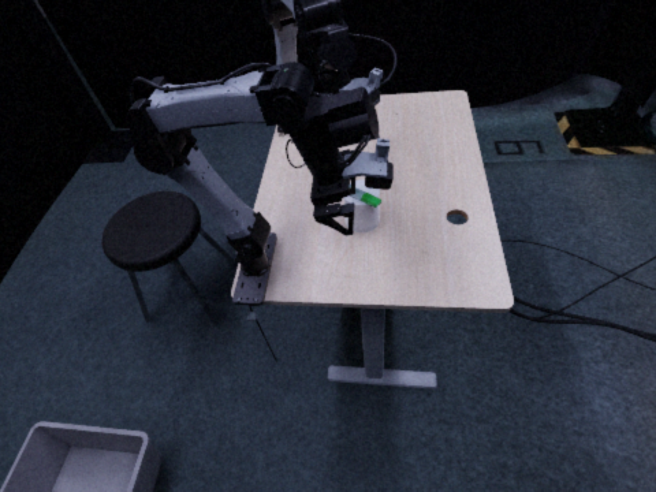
- For this photo, is the spot at (x=274, y=372) or the spot at (x=395, y=159) closer to the camera?
- The spot at (x=395, y=159)
- camera to the stool @ (x=166, y=216) distance pls
- Approx. 1.34 m
- the spot at (x=458, y=59) further from lens than the spot at (x=634, y=413)
(Y/N)
- Y
- The spot at (x=278, y=466) or the spot at (x=223, y=189): which one is nearer the camera?
- The spot at (x=223, y=189)
- Is the spot at (x=502, y=129) at less than 5 m from the camera? (Y/N)
- Y
